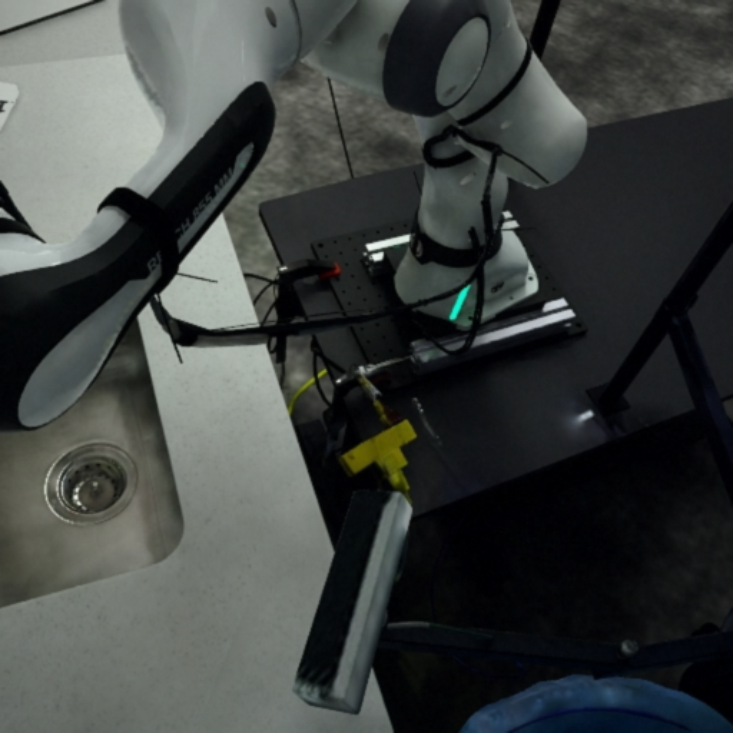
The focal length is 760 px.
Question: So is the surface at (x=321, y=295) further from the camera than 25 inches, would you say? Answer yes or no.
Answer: Yes.

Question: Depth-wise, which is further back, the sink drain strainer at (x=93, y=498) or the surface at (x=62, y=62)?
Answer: surface at (x=62, y=62)

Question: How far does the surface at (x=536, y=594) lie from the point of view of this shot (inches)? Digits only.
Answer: 68.6

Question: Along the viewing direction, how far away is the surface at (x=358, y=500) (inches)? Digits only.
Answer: 25.5

